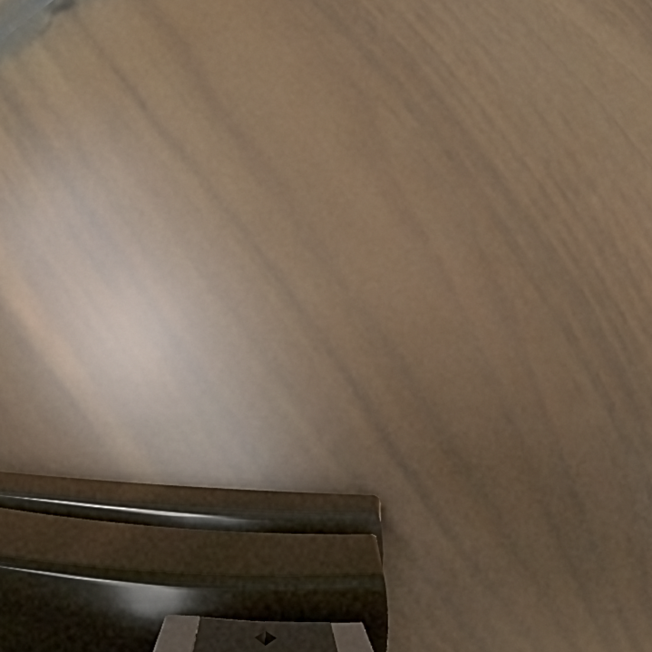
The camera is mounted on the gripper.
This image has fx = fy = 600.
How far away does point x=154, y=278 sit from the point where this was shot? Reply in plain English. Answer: It's 126 mm away.
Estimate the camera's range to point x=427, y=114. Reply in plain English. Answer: It's about 134 mm away.
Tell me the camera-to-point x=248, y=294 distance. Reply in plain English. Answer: Roughly 128 mm from the viewpoint.
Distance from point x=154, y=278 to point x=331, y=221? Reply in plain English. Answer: Around 40 mm, point to point.
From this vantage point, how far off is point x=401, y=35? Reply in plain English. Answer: Looks like 134 mm.
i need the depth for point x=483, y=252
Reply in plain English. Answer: The depth is 134 mm.
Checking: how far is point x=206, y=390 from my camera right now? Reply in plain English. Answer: Point x=206, y=390 sits about 126 mm away.
